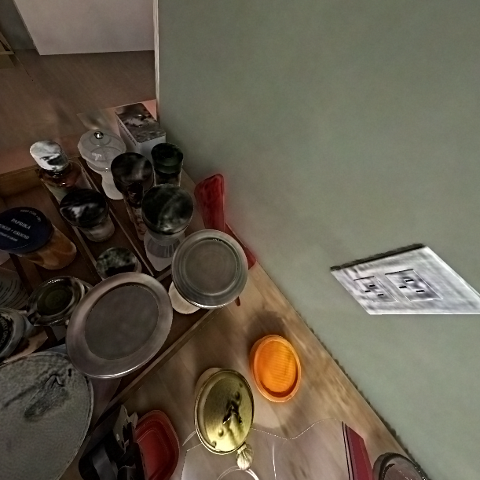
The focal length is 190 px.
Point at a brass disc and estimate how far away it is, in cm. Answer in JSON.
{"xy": [225, 417], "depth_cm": 20.9}
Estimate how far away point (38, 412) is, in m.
0.129
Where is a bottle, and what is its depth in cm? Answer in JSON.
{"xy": [69, 181], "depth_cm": 24.1}
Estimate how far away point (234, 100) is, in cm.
24.4
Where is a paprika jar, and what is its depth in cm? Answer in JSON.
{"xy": [16, 225], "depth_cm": 20.5}
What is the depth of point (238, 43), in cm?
20.4
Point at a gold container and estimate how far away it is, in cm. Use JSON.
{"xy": [244, 458], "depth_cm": 21.1}
